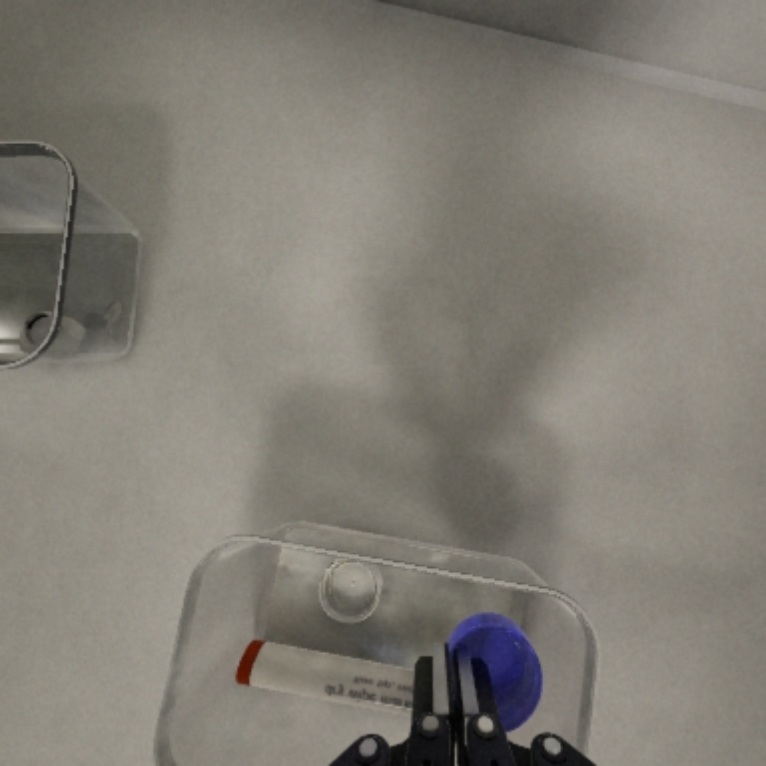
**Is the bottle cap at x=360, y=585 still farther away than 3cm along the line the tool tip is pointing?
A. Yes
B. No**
A.

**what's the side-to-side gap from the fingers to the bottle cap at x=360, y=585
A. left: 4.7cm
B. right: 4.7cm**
A.

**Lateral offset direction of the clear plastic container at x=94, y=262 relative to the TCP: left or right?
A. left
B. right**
A.

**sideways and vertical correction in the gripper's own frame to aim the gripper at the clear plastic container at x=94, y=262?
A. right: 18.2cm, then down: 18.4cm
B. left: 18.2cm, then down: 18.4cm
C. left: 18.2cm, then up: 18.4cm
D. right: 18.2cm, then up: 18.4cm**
C.

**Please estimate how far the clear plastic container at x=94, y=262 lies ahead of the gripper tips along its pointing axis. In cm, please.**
1.2cm

